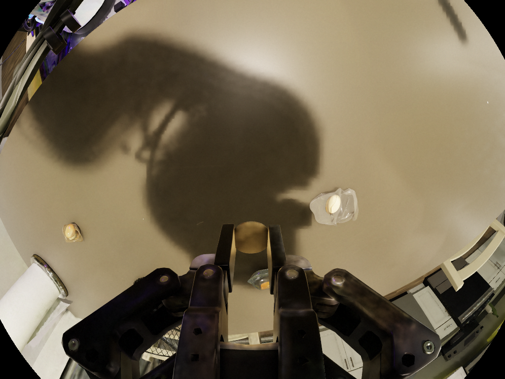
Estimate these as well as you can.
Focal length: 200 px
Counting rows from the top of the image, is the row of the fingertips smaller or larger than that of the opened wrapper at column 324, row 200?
larger

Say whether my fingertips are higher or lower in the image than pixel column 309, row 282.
higher

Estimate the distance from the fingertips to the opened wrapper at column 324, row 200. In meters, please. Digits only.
0.14

